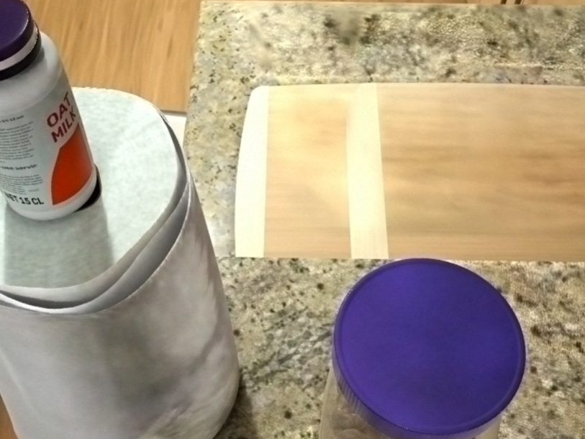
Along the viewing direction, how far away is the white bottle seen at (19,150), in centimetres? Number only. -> 32.0
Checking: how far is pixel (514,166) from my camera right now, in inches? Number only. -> 33.3
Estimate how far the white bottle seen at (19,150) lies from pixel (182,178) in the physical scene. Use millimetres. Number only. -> 95
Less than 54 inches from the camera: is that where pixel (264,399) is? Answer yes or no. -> Yes
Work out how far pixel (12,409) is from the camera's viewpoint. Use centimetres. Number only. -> 52.6
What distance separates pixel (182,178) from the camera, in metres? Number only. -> 0.395
